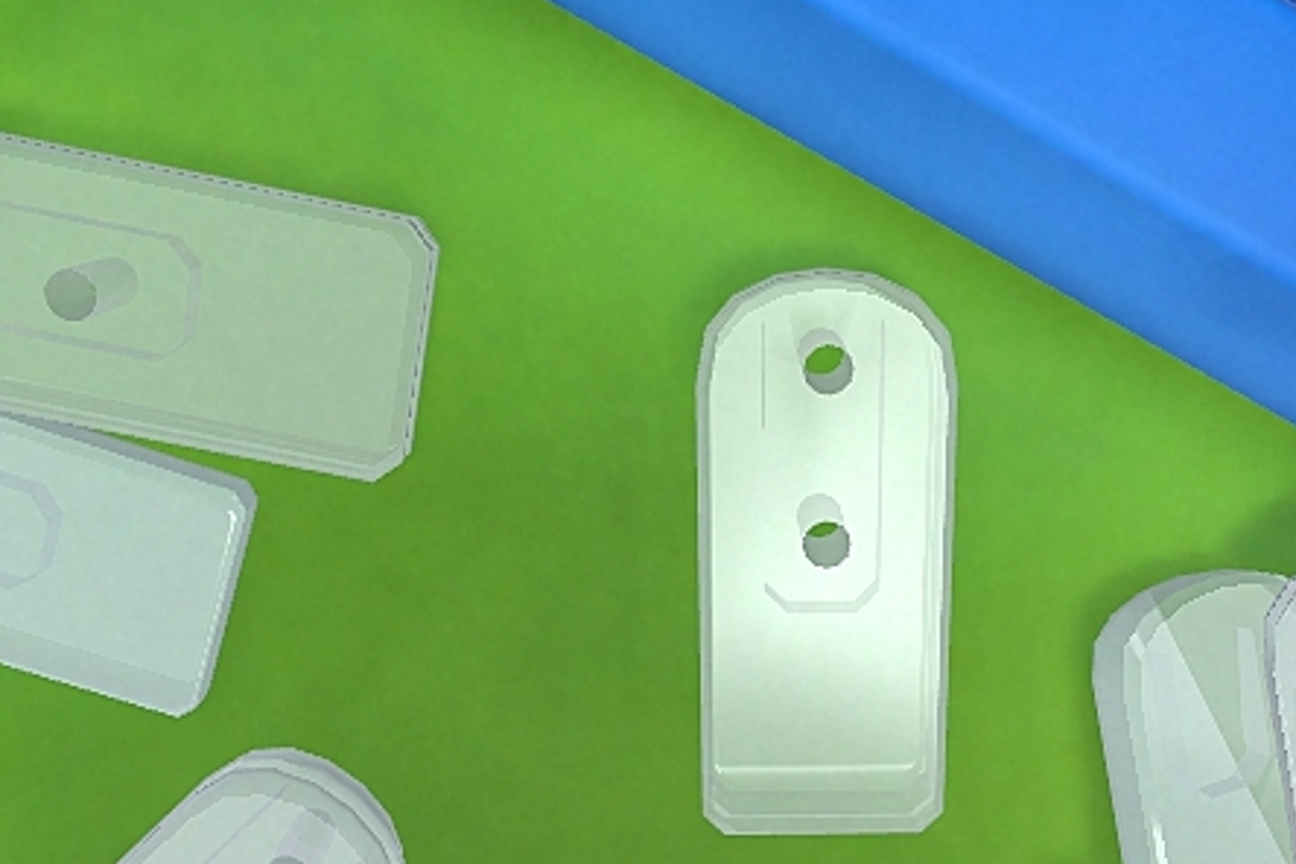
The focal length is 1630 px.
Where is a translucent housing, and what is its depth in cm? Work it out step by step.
Location: (789, 737)
Edge pixels: (826, 268), (826, 834)
Apparent size = 834 - 268 = 566 px
Real size ~ 4.8 cm
Depth = focal length * real size / apparent size = 1630 * 4.8 / 566 = 13.8 cm
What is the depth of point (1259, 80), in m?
0.107
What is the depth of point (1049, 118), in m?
0.108
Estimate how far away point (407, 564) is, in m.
0.146
